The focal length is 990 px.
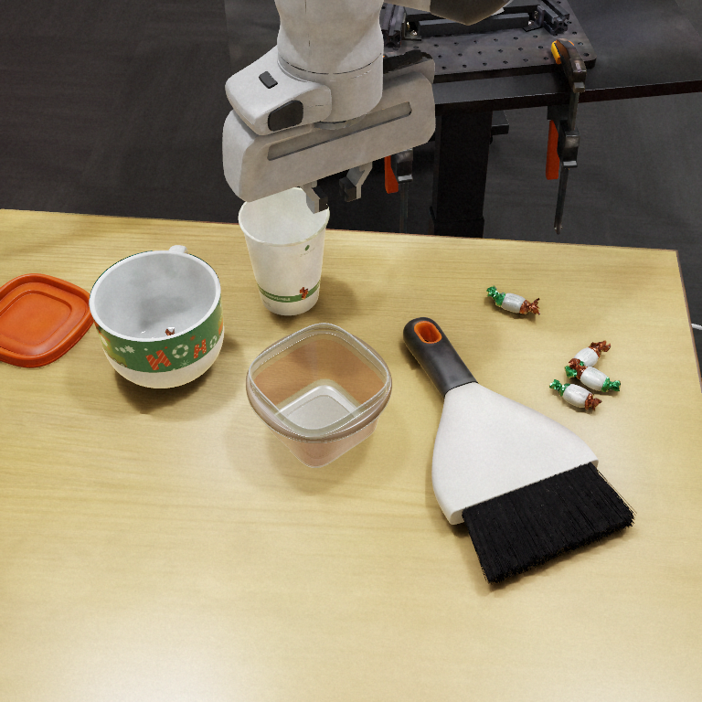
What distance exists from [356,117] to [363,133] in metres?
0.053

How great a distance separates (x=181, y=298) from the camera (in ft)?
3.250

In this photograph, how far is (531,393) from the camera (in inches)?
37.34

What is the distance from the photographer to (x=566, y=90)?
119.0 cm

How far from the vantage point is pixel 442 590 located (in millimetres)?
808

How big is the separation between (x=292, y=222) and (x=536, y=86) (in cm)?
38.6

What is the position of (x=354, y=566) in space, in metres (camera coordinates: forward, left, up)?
(0.823, -0.003, -0.179)

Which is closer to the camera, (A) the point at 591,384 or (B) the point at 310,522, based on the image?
(B) the point at 310,522

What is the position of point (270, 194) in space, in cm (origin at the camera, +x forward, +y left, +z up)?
(87.4, 7.2, 13.9)

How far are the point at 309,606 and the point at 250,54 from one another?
74.7 cm

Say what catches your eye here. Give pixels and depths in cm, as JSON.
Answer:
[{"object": "wrapped mint", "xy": [512, 299], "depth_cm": 101.3}, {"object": "food tub", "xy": [304, 390], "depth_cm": 94.1}, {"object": "white mug", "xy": [157, 278], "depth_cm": 97.3}]

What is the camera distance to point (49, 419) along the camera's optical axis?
0.929 m

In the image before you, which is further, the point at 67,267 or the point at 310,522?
the point at 67,267

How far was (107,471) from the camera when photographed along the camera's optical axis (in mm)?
889

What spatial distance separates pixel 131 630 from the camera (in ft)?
2.576

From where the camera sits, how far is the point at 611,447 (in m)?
0.905

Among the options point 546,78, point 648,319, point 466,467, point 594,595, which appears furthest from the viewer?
point 546,78

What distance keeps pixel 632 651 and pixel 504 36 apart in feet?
2.601
